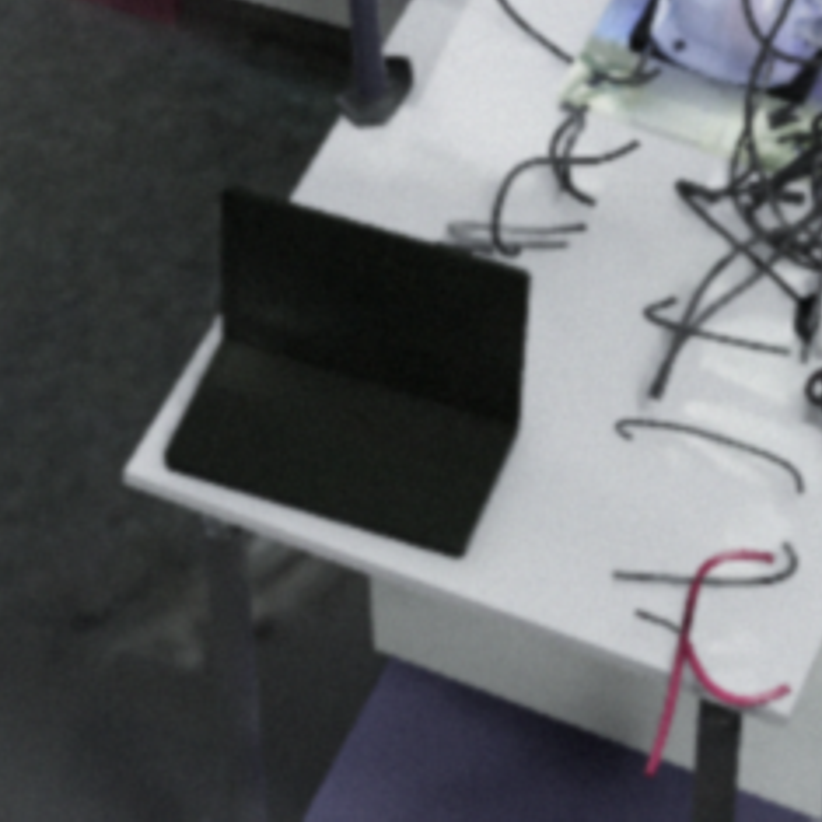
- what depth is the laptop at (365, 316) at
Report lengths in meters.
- 3.56 m.
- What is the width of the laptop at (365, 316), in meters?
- 0.27 m.
